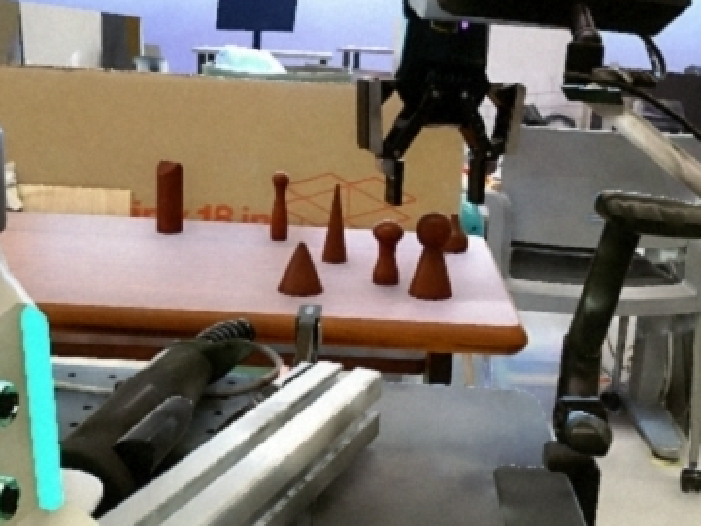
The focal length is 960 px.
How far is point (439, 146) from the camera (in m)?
1.100
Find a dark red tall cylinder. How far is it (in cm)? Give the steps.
Position in the image: (171, 189)
Endpoints: (169, 161), (169, 234)
Span in pixels = 234 - 161 = 73 px
Real span ≈ 7.6 cm
Depth = focal length · real span / span in pixels = 960 · 7.6 / 73 = 99.9 cm
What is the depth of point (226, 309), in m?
0.757
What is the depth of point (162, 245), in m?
0.954
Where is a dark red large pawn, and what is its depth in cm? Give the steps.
Position in the image: (432, 226)
Endpoints: (430, 212), (430, 300)
Span in pixels = 300 - 212 = 88 px
Real span ≈ 7.5 cm
Depth = focal length · real span / span in pixels = 960 · 7.5 / 88 = 81.8 cm
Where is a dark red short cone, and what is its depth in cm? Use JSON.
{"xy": [307, 276], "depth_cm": 80.6}
